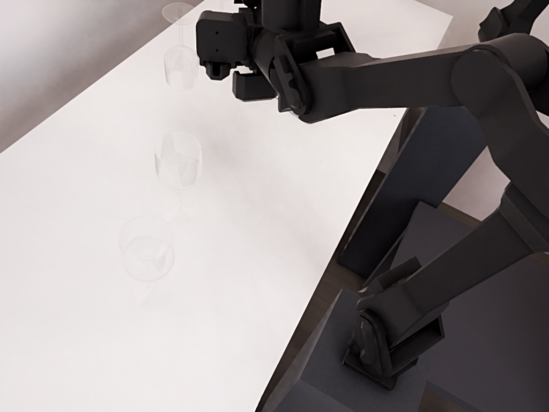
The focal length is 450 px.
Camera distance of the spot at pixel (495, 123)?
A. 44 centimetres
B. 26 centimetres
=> B
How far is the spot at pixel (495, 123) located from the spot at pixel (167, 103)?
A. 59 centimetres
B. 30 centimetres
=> A
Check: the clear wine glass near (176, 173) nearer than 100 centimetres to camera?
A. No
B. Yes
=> B
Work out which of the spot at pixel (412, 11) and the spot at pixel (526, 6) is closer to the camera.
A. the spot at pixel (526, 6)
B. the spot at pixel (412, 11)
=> A
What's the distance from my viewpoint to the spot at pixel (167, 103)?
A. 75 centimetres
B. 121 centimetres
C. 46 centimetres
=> A
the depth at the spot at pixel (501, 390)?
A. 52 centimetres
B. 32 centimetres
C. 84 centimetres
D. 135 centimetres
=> C
